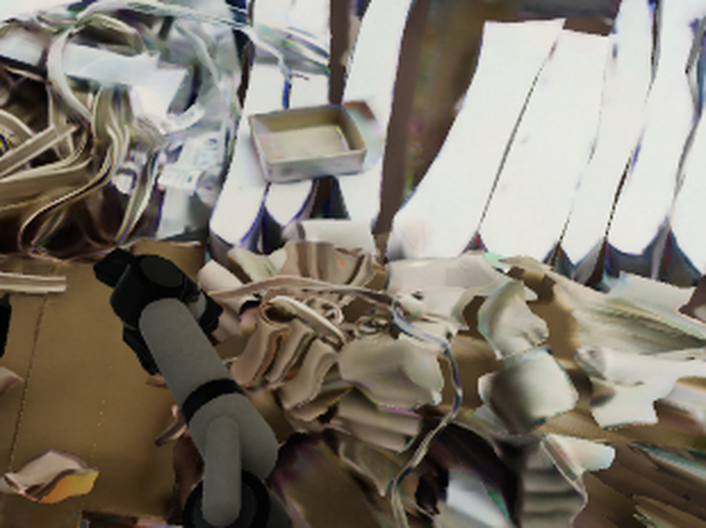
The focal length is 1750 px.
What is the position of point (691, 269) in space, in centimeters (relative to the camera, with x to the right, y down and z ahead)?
(47.0, 0.9, 241.1)

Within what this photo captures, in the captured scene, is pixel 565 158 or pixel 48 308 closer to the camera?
pixel 48 308

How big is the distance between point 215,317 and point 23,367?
364 millimetres

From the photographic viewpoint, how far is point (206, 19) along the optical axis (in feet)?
8.05

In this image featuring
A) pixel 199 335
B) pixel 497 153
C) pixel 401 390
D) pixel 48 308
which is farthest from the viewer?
pixel 497 153

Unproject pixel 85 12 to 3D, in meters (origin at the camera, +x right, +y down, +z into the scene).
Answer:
(-0.362, -0.341, 2.385)

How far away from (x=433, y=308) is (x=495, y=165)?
463mm

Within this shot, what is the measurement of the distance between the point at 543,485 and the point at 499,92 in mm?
719

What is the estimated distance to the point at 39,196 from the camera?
2302 millimetres

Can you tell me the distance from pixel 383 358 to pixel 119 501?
0.42 metres

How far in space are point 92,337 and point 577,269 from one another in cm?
66.0

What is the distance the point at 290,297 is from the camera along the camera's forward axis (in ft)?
6.84

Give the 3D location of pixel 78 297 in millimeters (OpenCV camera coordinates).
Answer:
(-360, 43, 2336)

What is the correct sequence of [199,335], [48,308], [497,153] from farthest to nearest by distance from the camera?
[497,153], [48,308], [199,335]

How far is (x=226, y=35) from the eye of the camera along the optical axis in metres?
2.52

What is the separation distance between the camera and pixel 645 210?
2452 mm

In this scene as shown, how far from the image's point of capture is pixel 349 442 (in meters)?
2.08

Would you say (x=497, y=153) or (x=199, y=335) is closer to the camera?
(x=199, y=335)

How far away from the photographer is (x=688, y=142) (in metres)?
2.58

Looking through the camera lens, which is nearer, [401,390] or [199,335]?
[199,335]

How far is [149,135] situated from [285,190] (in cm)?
20.7

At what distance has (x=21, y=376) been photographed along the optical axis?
2.26m

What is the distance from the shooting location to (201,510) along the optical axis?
1.68 m
